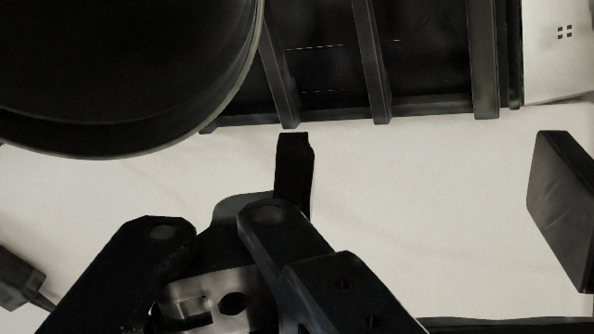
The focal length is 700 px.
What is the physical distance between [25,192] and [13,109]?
31.2 centimetres

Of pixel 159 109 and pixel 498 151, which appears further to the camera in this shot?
pixel 498 151

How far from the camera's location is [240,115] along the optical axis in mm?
465

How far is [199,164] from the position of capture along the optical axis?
1.745 ft

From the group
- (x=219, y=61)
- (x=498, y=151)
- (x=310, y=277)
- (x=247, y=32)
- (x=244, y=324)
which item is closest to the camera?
(x=310, y=277)

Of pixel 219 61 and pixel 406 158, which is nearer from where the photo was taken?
pixel 219 61

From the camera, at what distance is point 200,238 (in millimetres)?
127

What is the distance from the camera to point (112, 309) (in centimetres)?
10.0

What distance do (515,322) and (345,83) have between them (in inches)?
14.09

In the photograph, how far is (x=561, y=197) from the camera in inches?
5.86

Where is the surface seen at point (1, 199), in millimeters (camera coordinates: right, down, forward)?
(-261, 28, 616)

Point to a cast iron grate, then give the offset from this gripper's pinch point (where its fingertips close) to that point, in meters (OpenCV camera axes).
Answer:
[271,45], offset (-0.045, -0.069, 0.232)

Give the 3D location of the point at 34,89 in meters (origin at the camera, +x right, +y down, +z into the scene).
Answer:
(-0.120, -0.036, 0.319)

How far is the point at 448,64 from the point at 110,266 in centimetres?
35.1

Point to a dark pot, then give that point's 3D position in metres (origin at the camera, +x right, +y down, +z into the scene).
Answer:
[54,139], at (-0.109, -0.012, 0.312)

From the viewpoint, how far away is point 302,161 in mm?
147

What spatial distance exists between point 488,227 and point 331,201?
0.383 feet

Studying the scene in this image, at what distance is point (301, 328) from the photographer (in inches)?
3.97

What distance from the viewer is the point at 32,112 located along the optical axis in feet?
1.03
